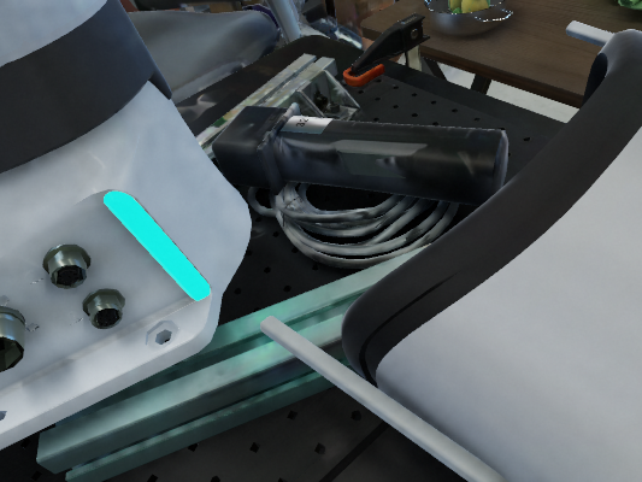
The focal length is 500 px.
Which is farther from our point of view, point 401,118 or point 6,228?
point 401,118

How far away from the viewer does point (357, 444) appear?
25.3 centimetres

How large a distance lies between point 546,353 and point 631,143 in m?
0.073

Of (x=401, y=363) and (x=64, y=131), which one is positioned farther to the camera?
(x=64, y=131)

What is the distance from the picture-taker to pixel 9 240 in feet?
0.665

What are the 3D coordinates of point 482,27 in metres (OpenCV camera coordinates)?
(0.184, -0.244, 0.557)

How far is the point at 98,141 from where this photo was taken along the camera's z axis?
0.679 feet

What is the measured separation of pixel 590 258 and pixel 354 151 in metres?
0.219

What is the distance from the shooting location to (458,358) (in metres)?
0.134

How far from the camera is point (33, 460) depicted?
28.9 centimetres

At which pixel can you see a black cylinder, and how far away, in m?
(416, 168), 0.315 m

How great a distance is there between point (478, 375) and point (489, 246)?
36mm

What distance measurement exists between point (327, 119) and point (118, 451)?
9.77 inches

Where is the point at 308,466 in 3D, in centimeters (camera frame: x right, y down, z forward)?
(-0.6, 11.4, 25.1)

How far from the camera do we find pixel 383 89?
0.492 m

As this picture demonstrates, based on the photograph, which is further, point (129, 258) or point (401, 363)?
point (129, 258)

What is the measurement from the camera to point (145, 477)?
0.267 metres

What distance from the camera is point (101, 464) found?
0.259m
